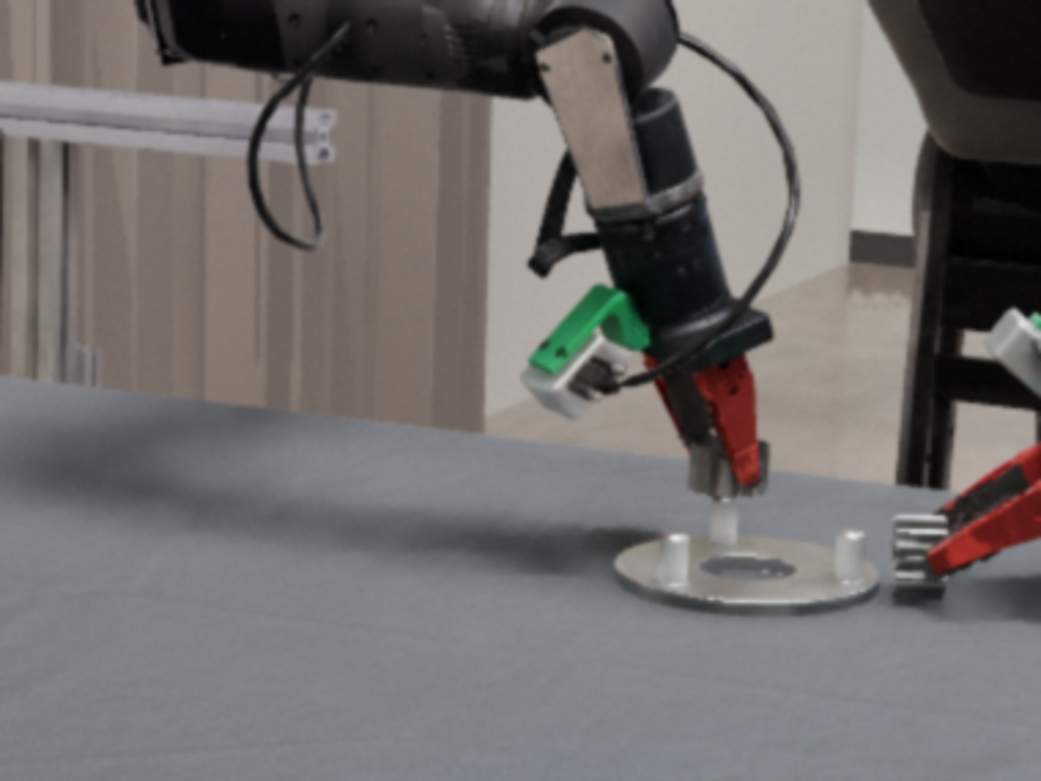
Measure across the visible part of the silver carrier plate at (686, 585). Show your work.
True span ≈ 13.2 cm
Edge pixels: (619, 556), (864, 556)
Span in the image = 864 − 619 = 245 px
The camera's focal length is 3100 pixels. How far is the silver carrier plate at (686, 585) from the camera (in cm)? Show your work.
Distance from the camera = focal length × true span ÷ span in the image = 3100 × 13.2 ÷ 245 = 167.0 cm
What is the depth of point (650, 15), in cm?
154.2
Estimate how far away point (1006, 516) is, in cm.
154.1
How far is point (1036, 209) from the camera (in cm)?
209.4
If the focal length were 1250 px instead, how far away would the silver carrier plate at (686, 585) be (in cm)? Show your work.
Distance from the camera = focal length × true span ÷ span in the image = 1250 × 13.2 ÷ 245 = 67.3 cm
